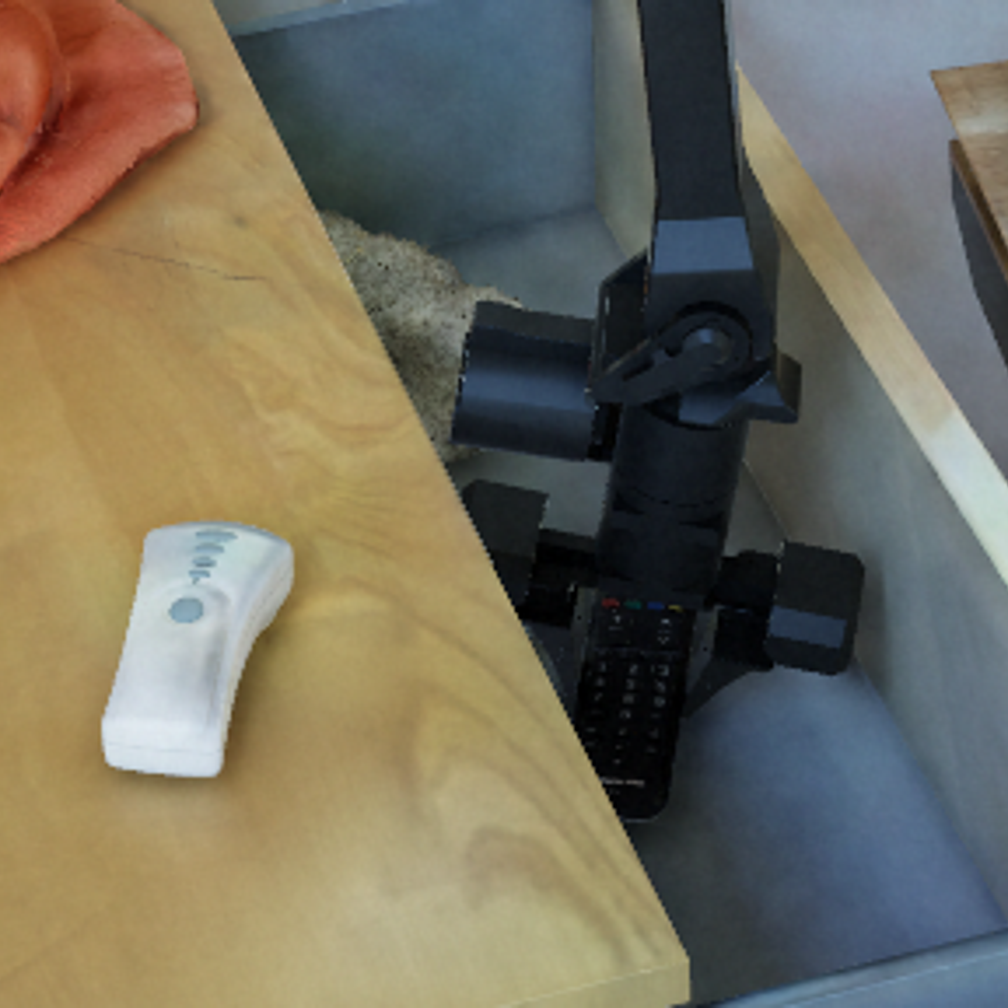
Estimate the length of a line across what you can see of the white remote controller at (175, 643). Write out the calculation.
Real size ~ 4.8 cm
Endpoints: (126, 632), (244, 660)
Size in the image = sqrt((244 - 126)**2 + (660 - 632)**2) = 121 px
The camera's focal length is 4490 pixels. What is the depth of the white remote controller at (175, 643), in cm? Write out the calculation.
Distance = focal length * real size / size in the image = 4490 * 4.8 / 121 = 178.1 cm
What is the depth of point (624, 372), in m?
1.912
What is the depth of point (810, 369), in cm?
210.0
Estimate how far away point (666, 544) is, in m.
1.987
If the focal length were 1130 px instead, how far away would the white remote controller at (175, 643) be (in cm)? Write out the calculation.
Distance = focal length * real size / size in the image = 1130 * 4.8 / 121 = 44.8 cm
